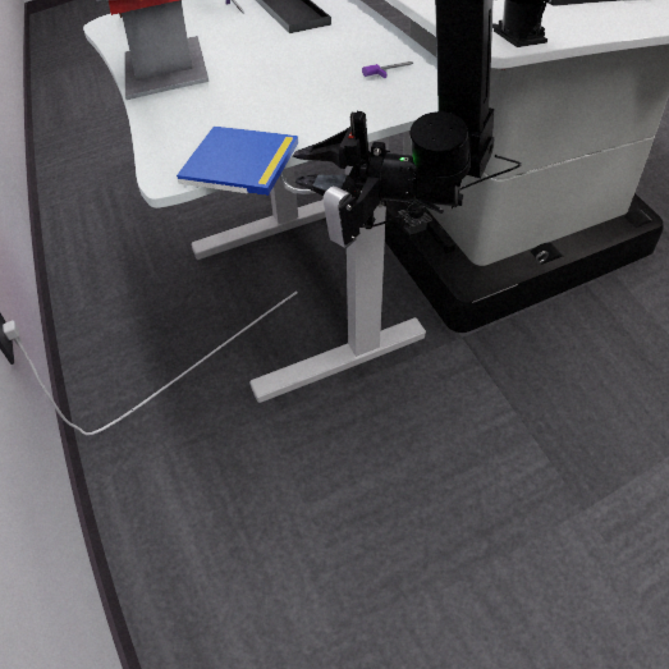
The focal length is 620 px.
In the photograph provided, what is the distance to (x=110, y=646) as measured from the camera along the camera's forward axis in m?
0.93

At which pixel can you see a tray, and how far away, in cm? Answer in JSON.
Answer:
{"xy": [305, 13], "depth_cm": 108.4}

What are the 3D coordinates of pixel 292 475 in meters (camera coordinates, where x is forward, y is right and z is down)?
(1.250, -0.087, 0.288)

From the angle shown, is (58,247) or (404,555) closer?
(404,555)

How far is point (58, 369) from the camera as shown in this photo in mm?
1384

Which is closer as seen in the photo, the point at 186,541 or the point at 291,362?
the point at 186,541

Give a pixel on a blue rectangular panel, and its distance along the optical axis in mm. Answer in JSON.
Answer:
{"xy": [252, 163], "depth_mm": 764}

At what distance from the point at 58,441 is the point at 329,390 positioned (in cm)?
59.8

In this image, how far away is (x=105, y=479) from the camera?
49.12 inches

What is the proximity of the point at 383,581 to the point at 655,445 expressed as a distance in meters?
0.68

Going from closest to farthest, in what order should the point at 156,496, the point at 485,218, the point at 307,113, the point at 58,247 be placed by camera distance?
1. the point at 307,113
2. the point at 156,496
3. the point at 485,218
4. the point at 58,247

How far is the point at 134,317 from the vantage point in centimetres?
152.0

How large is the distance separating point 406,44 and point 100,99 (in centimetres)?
166.6

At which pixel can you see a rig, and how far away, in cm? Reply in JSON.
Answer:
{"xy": [152, 31], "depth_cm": 87.2}

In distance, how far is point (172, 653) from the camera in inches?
40.31

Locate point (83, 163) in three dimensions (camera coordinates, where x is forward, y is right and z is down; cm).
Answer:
(195.0, -86.1, -57.8)

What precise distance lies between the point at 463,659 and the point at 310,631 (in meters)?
0.28

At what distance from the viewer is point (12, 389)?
0.99m

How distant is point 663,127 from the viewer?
2027mm

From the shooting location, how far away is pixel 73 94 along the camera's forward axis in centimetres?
226.6
